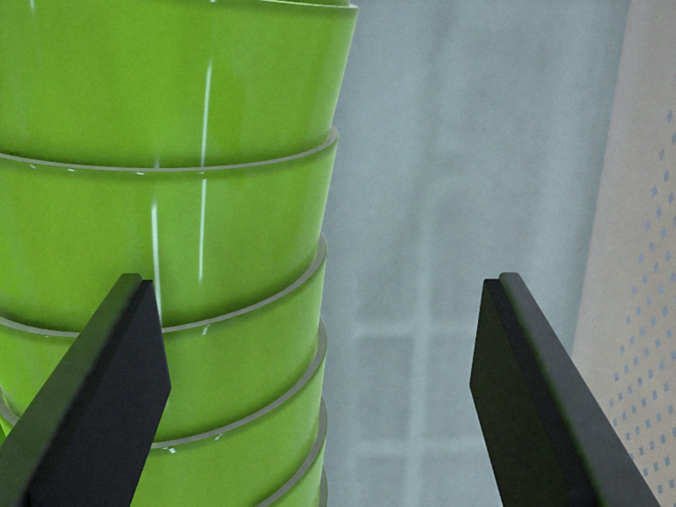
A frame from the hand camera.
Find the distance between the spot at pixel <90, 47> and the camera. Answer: roughly 11.9 centimeters
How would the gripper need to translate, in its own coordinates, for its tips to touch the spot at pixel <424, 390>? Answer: 4.5 centimeters right / 12.0 centimeters down / 11.7 centimeters forward
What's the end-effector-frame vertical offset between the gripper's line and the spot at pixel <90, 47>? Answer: 5.4 centimeters up
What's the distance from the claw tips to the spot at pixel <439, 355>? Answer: roughly 16.4 centimeters
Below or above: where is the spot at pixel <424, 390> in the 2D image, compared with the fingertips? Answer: below
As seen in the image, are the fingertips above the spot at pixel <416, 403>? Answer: yes
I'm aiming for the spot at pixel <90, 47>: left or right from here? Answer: left
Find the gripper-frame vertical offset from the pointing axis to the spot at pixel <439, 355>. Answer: 10.1 centimeters down
